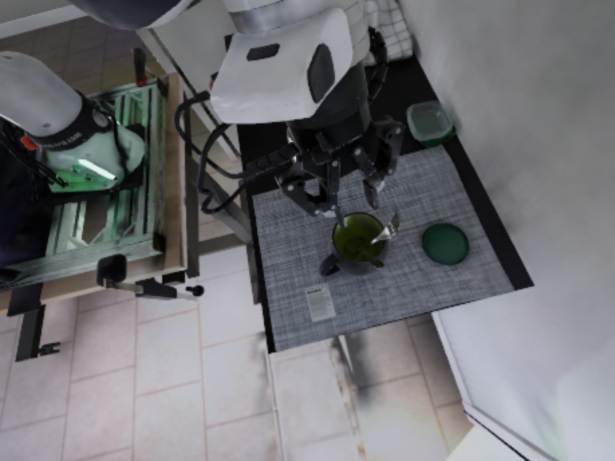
how far away is the round green disc located at <449, 243> from the small food container located at <437, 122>
No need to be exact.
around 12 inches
Tell me the distance from the camera to the round green disc located at <449, 243>. No need to be exact.
around 20 inches
Is the spot at pixel <204, 211> further back in the scene than the spot at pixel <387, 193>? Write 1 for yes and 0 for no.
0
Quick one: depth of the small food container located at <437, 122>? No need to be exact.
around 23 inches
What depth does the camera see the spot at pixel <280, 4> at? No need to be exact.
around 6 inches
Tell me which of the spot at pixel <393, 30> and the spot at pixel <452, 152> is more distant from the lens.
the spot at pixel <393, 30>
Out of the spot at pixel <390, 2> and the spot at pixel <492, 220>, which is closer in?
the spot at pixel <492, 220>
